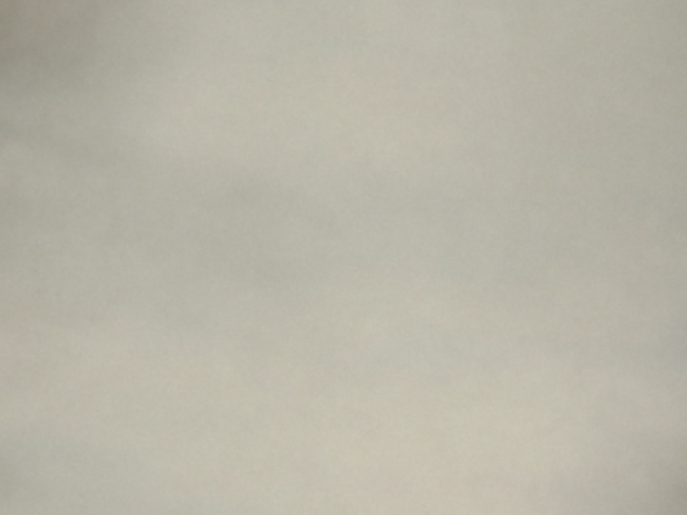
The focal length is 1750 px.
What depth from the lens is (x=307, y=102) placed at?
0.957 metres

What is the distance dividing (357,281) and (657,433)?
0.171 m

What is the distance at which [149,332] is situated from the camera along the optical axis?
0.895 metres

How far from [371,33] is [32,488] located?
1.025 ft

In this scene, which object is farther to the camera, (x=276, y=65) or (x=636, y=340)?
(x=276, y=65)

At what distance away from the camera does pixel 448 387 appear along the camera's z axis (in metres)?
0.863

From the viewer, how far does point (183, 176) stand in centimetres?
94.1

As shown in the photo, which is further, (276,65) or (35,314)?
(276,65)

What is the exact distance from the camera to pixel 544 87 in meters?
0.947

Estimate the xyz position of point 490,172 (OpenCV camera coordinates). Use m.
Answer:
(0.078, -0.045, 0.923)

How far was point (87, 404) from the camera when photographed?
87.8 cm

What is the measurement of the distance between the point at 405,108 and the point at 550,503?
0.240 metres

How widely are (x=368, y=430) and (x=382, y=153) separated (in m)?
0.161

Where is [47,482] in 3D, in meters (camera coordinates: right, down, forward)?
(-0.143, 0.109, 0.859)

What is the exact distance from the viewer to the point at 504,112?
94.1 cm

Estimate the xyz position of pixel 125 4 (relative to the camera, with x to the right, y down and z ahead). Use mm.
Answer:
(-125, -145, 1004)

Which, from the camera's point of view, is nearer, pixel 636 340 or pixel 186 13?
pixel 636 340

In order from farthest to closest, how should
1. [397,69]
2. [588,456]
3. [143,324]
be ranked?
1. [397,69]
2. [143,324]
3. [588,456]

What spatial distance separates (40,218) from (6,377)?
9.4cm

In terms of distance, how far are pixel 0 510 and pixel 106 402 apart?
0.072 meters

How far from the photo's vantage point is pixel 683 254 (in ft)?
2.911

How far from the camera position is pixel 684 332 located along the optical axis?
86.5cm

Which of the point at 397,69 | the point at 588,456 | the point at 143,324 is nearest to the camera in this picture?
the point at 588,456
